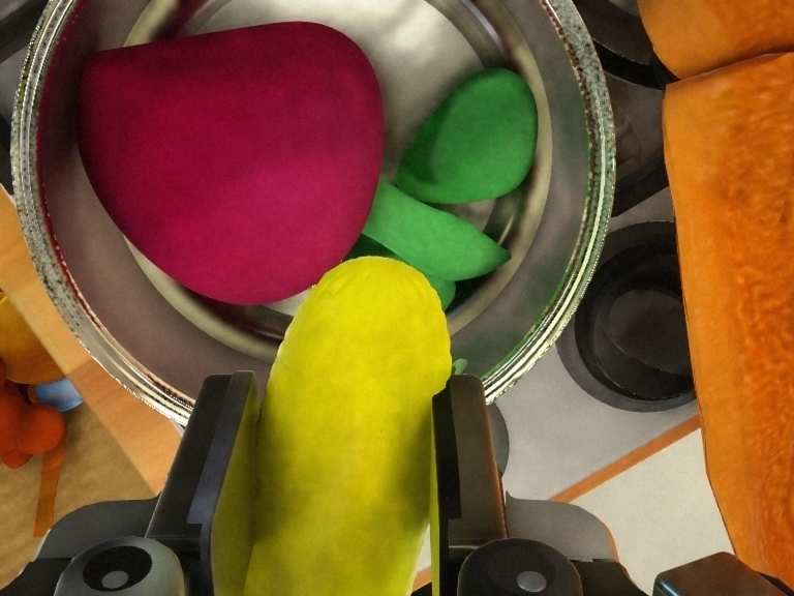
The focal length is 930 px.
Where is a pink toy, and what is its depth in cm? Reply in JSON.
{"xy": [300, 109], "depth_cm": 21.7}
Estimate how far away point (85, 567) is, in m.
0.090
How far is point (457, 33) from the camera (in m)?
0.247
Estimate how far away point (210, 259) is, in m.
0.216
